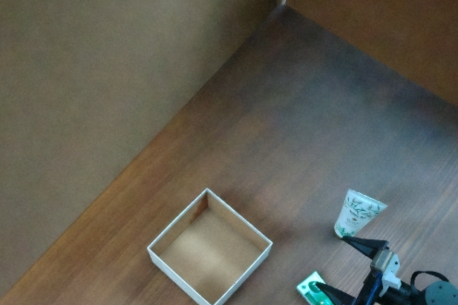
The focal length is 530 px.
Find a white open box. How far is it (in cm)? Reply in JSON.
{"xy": [202, 268], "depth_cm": 118.4}
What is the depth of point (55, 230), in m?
1.19
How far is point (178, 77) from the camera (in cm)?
120.0
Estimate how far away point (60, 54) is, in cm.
82.4
